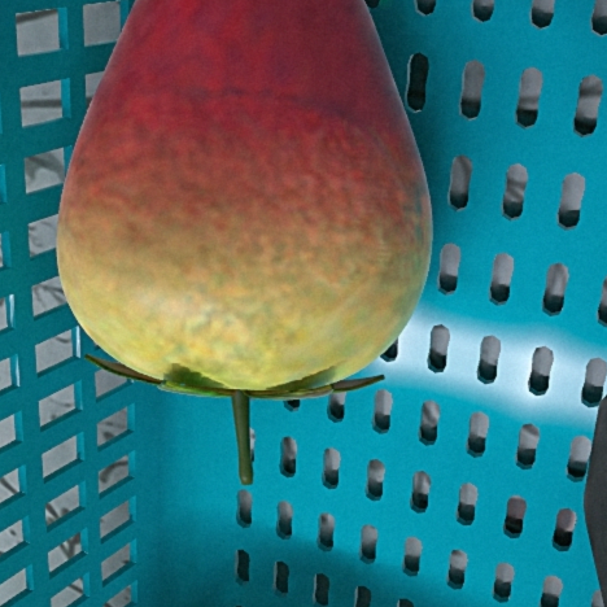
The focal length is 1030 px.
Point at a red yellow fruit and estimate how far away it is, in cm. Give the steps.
Location: (248, 62)
Edges: (84, 118), (429, 269)
Apparent size = √((429 - 84)² + (269 - 118)²) = 377 px
Real size ≈ 5.3 cm
Distance = focal length · real size / apparent size = 1030 · 5.3 / 377 = 14.5 cm
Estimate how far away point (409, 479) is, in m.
0.19
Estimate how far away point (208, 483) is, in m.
0.21
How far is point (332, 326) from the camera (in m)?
0.14
